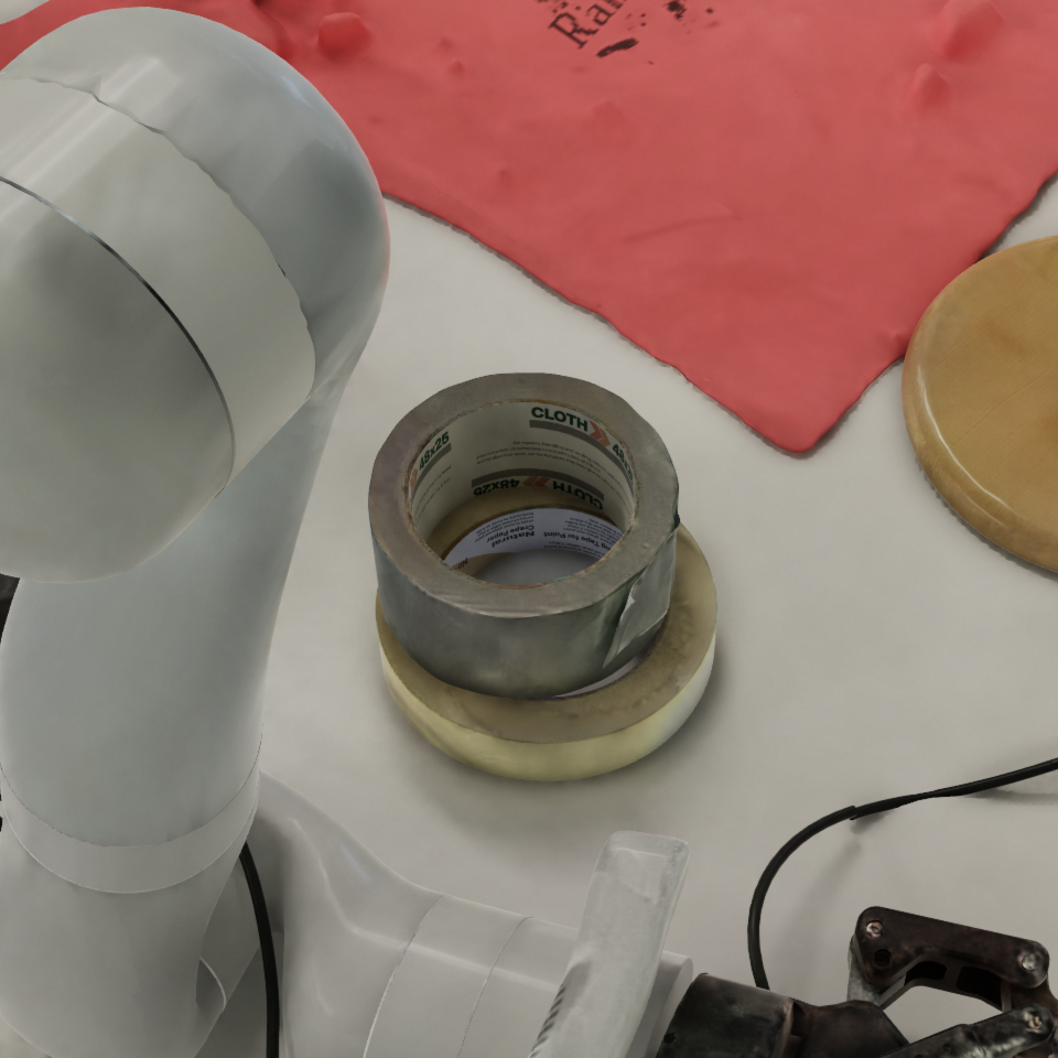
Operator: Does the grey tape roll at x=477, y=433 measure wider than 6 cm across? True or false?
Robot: true
